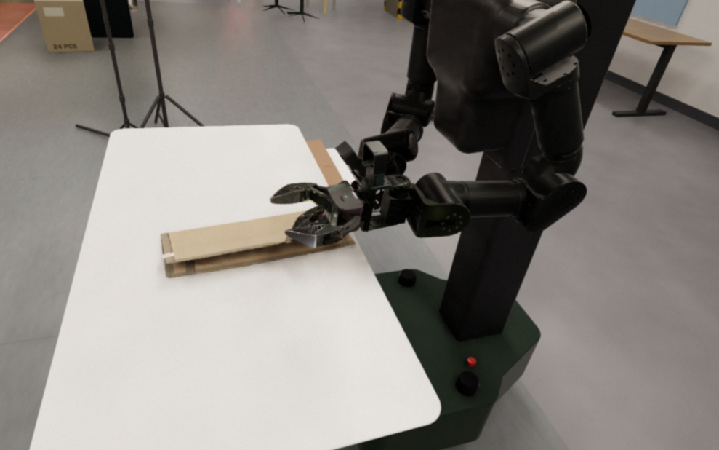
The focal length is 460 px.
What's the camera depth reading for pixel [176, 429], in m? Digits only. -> 0.68
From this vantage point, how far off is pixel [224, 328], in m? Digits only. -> 0.84
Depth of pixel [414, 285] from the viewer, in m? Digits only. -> 1.71
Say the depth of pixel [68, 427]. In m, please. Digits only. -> 0.66
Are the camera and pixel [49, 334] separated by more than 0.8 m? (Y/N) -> Y
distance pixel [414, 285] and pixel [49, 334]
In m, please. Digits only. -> 1.40
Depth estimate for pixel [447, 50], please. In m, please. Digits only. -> 0.97
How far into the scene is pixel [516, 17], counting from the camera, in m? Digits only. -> 0.79
